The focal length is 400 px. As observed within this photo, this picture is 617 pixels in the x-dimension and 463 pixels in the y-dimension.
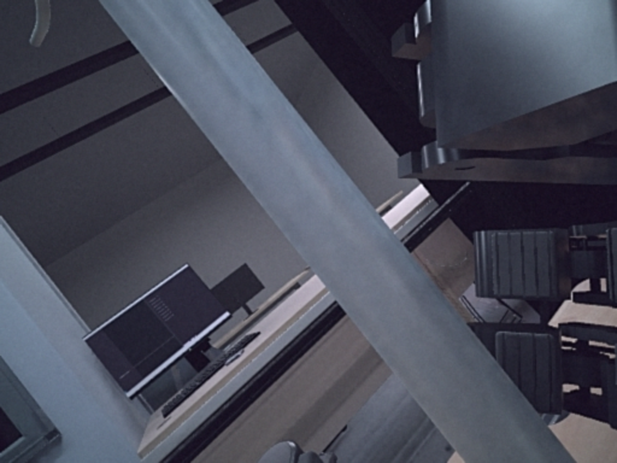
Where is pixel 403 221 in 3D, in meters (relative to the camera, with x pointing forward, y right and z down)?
(1.645, 0.392, -0.042)

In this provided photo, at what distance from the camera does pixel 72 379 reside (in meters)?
1.166

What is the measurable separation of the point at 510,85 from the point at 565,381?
108mm

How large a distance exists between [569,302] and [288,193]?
2.091ft

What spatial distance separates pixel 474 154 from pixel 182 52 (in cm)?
5.9

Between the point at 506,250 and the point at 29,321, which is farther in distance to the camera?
the point at 29,321

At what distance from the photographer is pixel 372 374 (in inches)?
56.64

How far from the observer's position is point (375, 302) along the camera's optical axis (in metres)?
0.078

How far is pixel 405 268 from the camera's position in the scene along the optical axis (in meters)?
0.079

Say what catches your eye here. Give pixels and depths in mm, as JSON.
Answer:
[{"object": "white hook stand", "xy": [298, 164], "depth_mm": 78}]

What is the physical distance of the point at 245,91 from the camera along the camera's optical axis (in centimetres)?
7.8

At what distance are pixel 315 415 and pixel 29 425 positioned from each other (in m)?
0.832

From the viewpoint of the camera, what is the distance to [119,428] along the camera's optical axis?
3.886ft

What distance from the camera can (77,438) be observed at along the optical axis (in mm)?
1133

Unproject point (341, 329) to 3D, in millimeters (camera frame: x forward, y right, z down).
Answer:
(1447, 121, 357)

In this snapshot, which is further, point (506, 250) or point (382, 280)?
point (506, 250)

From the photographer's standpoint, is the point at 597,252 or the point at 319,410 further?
the point at 319,410

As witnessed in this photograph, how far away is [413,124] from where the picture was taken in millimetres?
1527
